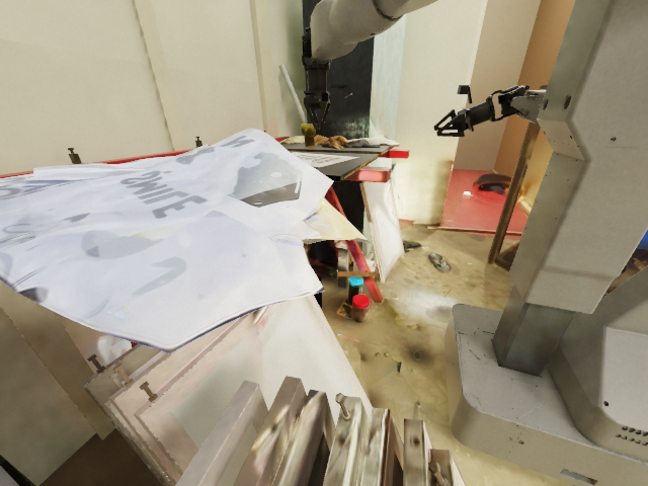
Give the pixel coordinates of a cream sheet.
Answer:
[334, 230]

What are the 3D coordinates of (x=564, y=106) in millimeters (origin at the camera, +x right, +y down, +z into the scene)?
(516, -292, 538)

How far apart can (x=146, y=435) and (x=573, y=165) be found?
1.000 meters

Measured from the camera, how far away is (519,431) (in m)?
0.703

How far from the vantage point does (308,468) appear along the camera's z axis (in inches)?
11.72

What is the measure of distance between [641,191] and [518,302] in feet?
1.283

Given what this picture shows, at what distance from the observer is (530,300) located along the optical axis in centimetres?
70.4

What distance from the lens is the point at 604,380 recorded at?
0.643m

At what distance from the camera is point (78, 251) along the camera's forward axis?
0.756ft

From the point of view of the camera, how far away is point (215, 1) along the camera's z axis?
42.12 inches

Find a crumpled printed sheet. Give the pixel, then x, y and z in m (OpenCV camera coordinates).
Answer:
[86, 170], at (-0.402, -0.123, 0.426)

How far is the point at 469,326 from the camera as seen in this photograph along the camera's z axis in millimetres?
1014

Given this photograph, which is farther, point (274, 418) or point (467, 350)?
point (467, 350)

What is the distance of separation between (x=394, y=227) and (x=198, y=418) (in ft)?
5.510

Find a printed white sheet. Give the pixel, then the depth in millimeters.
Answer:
[148,281], 217 millimeters

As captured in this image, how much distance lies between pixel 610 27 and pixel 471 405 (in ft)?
2.992

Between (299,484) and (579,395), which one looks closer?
(299,484)

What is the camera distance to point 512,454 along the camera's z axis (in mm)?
749

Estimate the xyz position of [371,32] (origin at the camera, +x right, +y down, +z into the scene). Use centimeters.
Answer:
(9.4, -41.9, 50.1)

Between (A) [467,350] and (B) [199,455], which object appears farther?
(A) [467,350]

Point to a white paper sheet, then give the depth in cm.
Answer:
(321, 159), 81.7 cm
